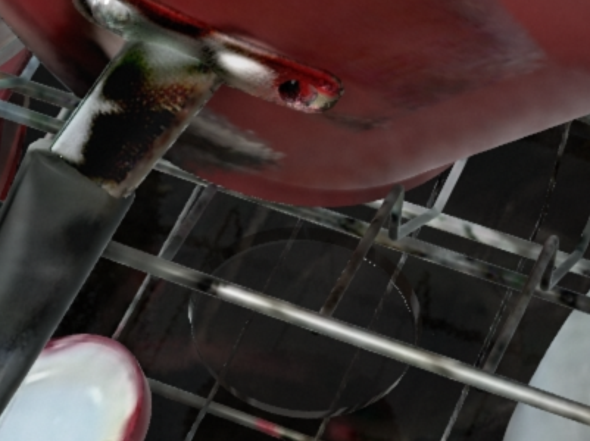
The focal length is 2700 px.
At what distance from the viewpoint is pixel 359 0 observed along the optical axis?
1.370ft

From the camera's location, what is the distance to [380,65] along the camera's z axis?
432 millimetres

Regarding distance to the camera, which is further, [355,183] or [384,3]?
[355,183]

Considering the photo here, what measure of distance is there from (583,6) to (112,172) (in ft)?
0.260

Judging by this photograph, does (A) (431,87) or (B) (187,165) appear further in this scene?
(B) (187,165)

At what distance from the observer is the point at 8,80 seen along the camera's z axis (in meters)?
0.534

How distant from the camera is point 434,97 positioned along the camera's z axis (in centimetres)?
44.1

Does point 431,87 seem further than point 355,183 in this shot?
No

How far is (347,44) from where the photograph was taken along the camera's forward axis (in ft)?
1.403

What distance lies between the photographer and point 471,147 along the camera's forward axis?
0.473m

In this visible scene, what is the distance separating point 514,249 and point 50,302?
12.1 cm

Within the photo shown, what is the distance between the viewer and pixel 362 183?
0.487 metres

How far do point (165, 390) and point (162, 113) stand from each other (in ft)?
0.805

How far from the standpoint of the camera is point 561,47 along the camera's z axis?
0.425 meters

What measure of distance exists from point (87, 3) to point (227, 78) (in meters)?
0.026

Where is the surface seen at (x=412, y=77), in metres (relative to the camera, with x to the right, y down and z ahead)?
(0.019, -0.023, 0.434)

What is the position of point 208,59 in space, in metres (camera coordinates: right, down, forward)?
(-0.014, -0.026, 0.435)
